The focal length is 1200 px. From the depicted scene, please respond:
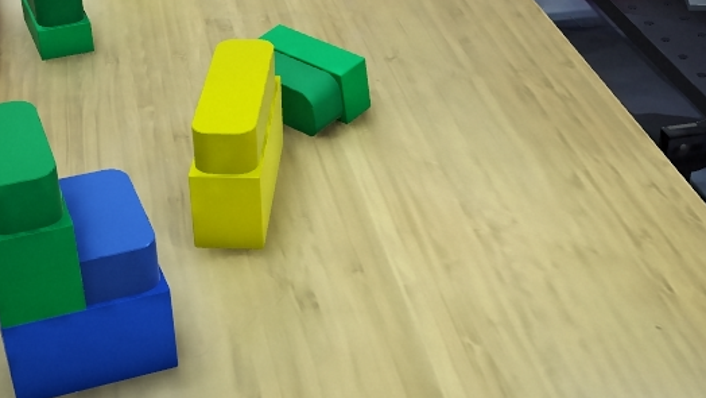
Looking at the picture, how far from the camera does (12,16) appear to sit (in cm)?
74.7

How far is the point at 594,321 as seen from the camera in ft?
1.614

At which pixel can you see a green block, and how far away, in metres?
(31,265), 0.418 metres

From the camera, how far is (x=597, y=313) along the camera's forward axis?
1.629ft

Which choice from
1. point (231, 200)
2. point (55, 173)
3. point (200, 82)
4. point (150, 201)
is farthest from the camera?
point (200, 82)

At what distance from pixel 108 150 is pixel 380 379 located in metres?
0.221

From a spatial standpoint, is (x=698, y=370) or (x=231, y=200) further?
(x=231, y=200)

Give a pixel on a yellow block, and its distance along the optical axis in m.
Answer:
[233,215], 0.525 m

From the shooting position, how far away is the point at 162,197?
57.1cm

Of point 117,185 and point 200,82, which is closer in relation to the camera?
point 117,185

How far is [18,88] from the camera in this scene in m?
0.666

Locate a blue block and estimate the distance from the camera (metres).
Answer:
(139, 288), 0.443 metres

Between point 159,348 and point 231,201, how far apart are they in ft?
0.284

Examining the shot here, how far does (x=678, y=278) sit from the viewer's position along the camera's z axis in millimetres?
517

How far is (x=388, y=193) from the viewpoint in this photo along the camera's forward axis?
573 millimetres

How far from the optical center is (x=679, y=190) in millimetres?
574

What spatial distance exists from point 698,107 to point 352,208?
0.935 ft

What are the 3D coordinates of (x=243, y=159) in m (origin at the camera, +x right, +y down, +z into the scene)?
(-0.047, -0.017, 0.512)

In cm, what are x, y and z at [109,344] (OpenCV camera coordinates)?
(-9.2, 5.5, 44.9)

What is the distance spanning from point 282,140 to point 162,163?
0.062m
